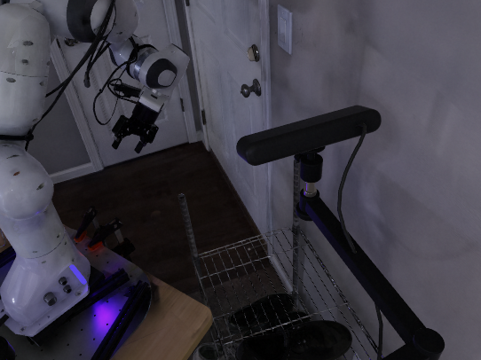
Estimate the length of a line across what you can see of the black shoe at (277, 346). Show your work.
True size: about 31.0 cm
Edge pixels: (236, 351), (352, 338)
Size in pixels = sqrt((352 - 236)^2 + (351 - 338)^2) = 117 px
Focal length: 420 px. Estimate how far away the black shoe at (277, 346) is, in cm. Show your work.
Distance from the camera = focal length * true size / size in pixels = 420 * 31.0 / 117 = 111.3 cm
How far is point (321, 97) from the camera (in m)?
1.114
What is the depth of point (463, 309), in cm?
81.4
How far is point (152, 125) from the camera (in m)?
1.297
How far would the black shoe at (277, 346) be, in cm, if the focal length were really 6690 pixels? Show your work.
Distance from the camera = focal length * true size / size in pixels = 6690 * 31.0 / 117 = 1772.6 cm
